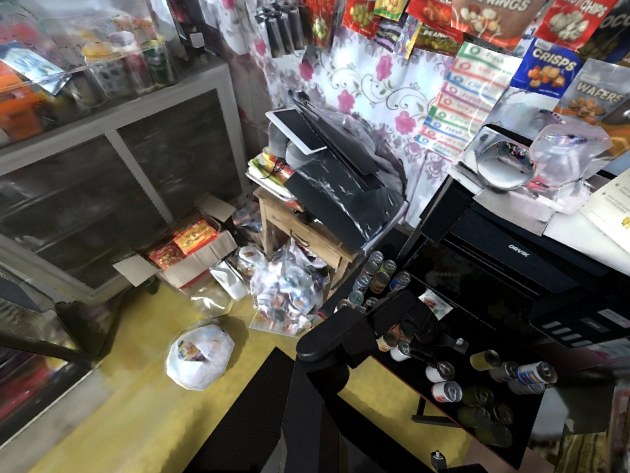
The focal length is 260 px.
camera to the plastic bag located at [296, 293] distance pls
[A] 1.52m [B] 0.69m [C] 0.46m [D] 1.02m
[A]
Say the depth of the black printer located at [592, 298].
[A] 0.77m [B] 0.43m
[B]
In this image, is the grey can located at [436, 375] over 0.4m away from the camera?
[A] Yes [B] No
[A]
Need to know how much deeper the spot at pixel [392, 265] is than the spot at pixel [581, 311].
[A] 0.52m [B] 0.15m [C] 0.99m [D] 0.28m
[A]
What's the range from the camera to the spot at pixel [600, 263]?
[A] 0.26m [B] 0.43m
[B]
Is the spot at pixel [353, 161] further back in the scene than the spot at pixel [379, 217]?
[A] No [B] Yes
[A]
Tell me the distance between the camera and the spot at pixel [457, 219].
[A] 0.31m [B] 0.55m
[B]
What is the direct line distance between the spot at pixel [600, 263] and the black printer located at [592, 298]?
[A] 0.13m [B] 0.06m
[B]
